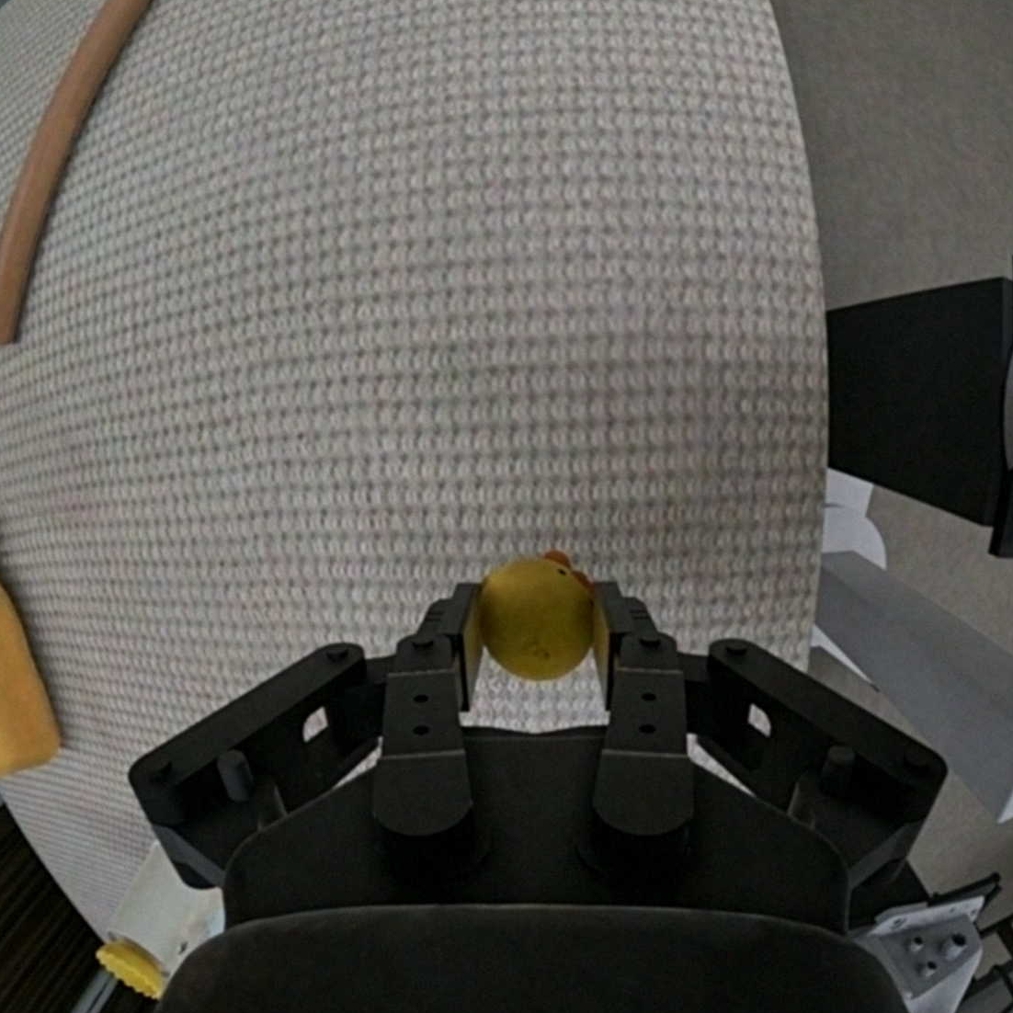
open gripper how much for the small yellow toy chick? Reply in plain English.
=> Just about 3.2 cm.
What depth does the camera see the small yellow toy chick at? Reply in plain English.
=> 14.2 cm, roughly.
